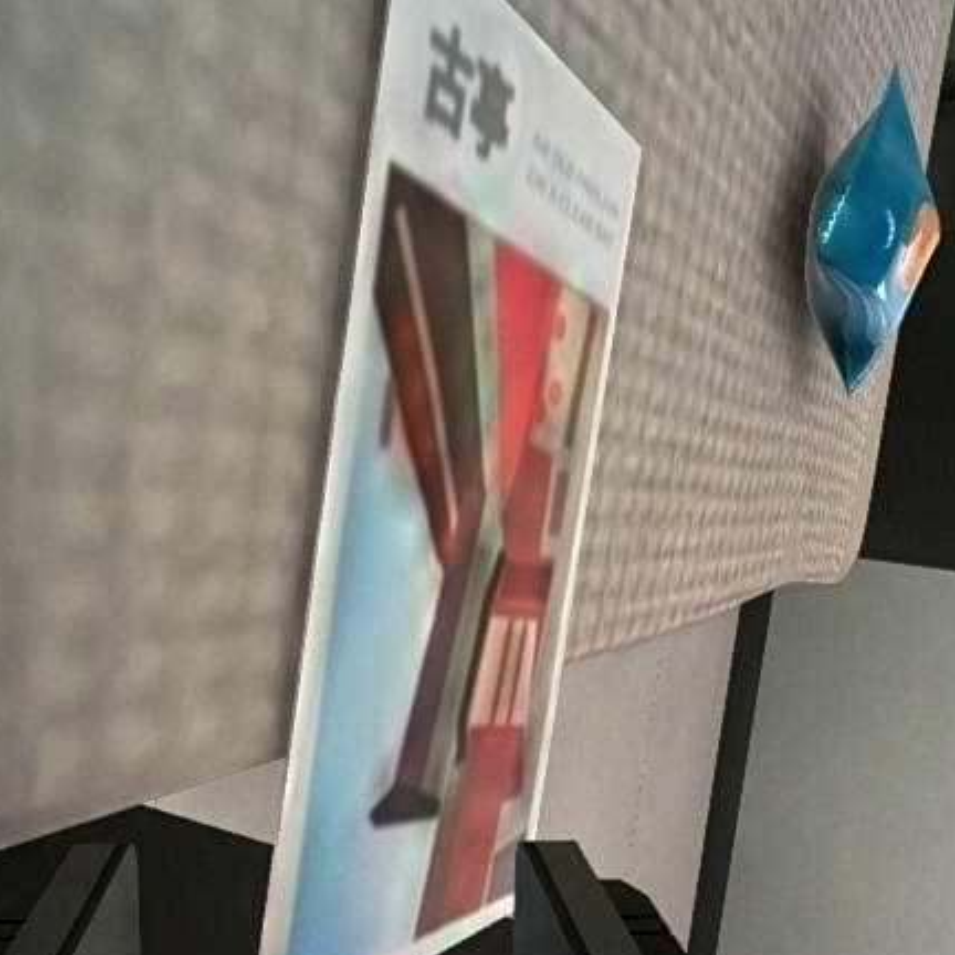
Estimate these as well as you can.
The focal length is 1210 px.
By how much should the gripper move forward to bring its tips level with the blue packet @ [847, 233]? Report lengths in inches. Around 7.3 in forward.
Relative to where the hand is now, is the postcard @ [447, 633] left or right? Should be right.
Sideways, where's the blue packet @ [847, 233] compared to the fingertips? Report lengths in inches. It's 5.2 in right.
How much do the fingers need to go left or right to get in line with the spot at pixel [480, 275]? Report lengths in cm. Should be 2.2 cm right.
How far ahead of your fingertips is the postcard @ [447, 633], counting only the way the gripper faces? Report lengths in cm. Looks like 4.3 cm.
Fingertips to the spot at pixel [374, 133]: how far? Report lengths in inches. Looks like 3.8 in.
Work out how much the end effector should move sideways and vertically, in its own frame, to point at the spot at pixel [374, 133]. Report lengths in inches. It's 0.2 in right and 3.7 in up.
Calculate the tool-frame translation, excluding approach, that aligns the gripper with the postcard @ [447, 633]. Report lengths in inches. Go 0.7 in right and 1.1 in up.
